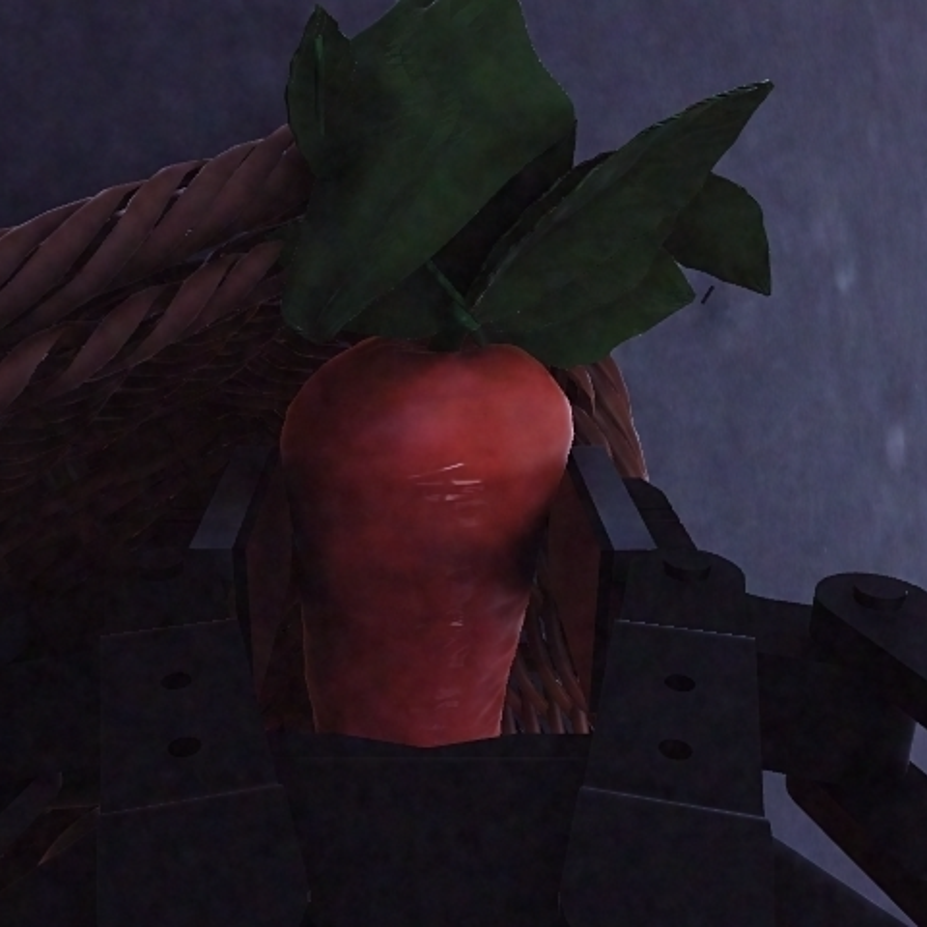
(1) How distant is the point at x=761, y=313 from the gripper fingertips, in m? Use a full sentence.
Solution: Measured from the fingertips, the point at x=761, y=313 is 0.207 m away.
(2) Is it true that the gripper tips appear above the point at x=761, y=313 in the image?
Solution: No.
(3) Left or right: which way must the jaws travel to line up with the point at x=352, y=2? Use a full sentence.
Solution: The point at x=352, y=2 lies to the gripper's left.
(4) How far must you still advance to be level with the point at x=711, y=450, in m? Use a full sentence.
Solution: The forward offset of the point at x=711, y=450 from the gripper's fingertips along the gripper's axis is 0.139 m.
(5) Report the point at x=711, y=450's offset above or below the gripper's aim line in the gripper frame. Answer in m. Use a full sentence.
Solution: The up/down move of the end effector in its own frame that lines it up with the point at x=711, y=450 is 0.042 m down.
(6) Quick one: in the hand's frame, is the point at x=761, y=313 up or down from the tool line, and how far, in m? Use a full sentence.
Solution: The TCP, moving up or down in the gripper frame to center on the point at x=761, y=313, needs to go 0.013 m down.
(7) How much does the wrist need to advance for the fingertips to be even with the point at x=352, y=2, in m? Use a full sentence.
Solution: The axial distance from the jaws to the point at x=352, y=2 is 0.101 m.
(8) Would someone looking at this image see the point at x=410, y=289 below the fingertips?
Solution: No.
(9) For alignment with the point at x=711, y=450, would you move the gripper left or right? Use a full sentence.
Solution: Horizontally, the point at x=711, y=450 is offset from the gripper to the right.
